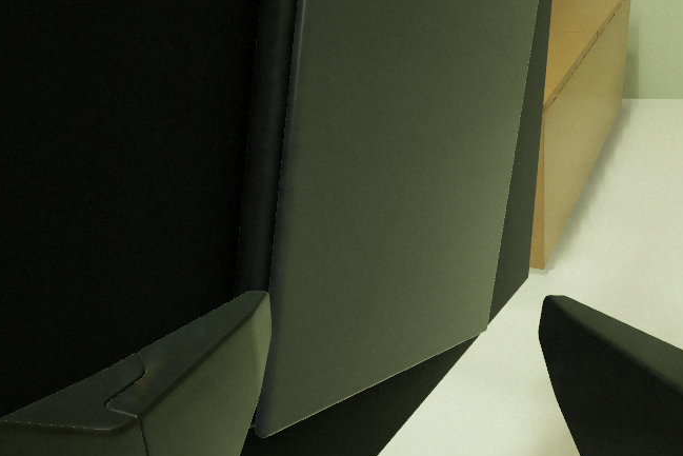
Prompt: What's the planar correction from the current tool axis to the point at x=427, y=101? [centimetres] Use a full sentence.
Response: Move the gripper 1.8 centimeters to the right and 2.7 centimeters up.

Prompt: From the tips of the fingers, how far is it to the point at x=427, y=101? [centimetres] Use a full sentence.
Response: The gap between the jaw tips and the point at x=427, y=101 is about 15.0 centimeters.

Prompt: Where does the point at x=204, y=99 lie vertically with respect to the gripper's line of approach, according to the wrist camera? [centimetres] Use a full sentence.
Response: In the gripper frame, the vertical correction needed to align with the point at x=204, y=99 is 3.7 centimeters up.

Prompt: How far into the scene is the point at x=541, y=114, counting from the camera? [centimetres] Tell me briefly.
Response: The point at x=541, y=114 is at a depth of 47.2 centimeters.

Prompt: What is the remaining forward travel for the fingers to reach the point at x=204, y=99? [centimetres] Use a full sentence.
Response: Along the tool axis, the point at x=204, y=99 sits beyond the tool tip by 6.9 centimeters.

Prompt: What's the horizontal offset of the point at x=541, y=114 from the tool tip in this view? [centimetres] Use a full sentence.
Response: Measured left/right from the fingertips, the point at x=541, y=114 sits 14.7 centimeters to the right.

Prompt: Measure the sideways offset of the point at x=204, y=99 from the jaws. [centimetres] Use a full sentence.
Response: For the fingers to line up with the point at x=204, y=99, the hand should shift 5.9 centimeters to the left.

